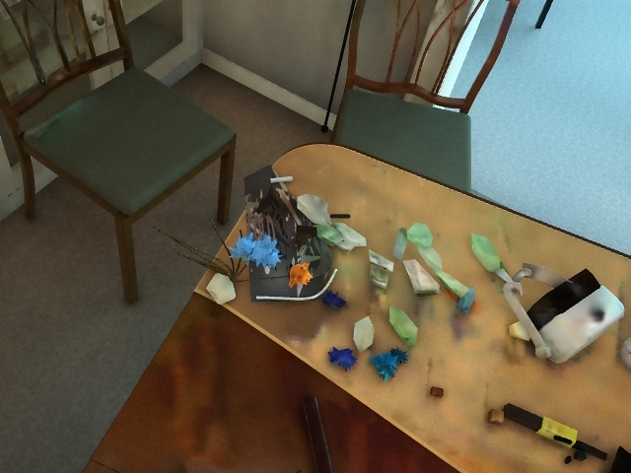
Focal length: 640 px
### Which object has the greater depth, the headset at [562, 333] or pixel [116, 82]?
pixel [116, 82]

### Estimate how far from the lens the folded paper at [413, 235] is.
approximately 117cm

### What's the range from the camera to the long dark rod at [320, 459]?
approximately 95cm

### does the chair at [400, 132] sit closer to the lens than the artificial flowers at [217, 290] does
no

